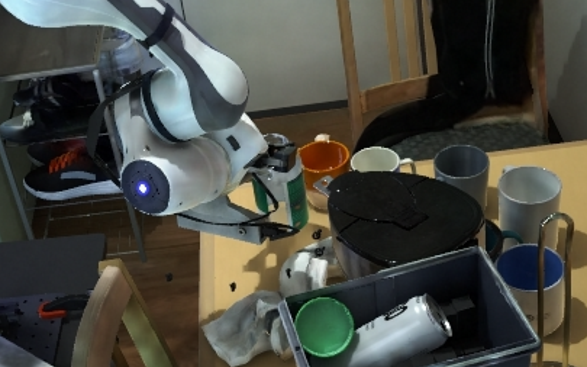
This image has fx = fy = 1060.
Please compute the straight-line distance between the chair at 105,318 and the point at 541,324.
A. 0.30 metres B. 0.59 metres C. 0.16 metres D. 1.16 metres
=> B
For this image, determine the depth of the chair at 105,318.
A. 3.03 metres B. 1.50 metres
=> B
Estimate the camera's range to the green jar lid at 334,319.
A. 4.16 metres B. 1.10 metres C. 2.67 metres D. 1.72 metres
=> B
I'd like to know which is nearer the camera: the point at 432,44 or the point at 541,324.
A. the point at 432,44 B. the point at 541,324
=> B
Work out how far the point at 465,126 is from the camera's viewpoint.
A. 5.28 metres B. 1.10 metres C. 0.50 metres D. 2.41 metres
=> D
